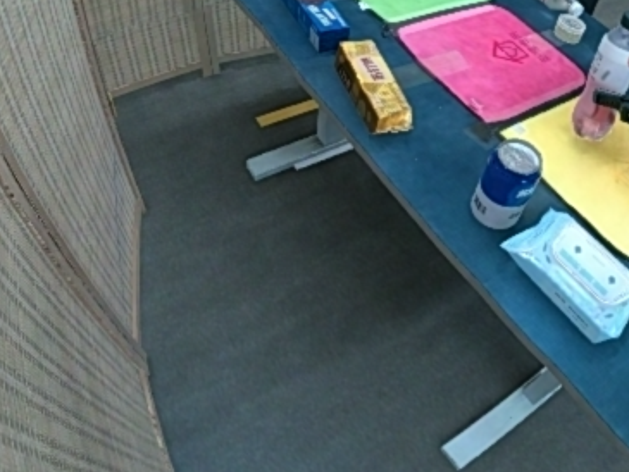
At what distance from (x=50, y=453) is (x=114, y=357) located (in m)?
0.483

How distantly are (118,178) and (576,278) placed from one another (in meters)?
1.092

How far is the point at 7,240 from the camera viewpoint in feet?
1.890

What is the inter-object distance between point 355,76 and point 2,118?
51.3 cm

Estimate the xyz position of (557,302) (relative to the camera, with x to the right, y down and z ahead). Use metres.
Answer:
(0.274, 0.085, 0.534)

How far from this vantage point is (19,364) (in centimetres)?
51.1

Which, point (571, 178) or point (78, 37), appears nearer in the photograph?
point (571, 178)

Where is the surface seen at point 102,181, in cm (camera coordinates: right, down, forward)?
(-48.9, -10.3, 109.5)

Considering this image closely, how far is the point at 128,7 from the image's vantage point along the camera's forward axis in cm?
144.1

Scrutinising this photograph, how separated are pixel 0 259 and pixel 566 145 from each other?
798mm

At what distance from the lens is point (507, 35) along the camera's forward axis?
85.5 cm

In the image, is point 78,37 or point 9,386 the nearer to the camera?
point 9,386

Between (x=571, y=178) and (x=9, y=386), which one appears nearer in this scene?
(x=9, y=386)

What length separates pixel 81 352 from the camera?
769mm

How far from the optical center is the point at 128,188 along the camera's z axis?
1338 mm

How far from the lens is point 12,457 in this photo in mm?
409

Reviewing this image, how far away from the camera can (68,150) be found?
0.874 m
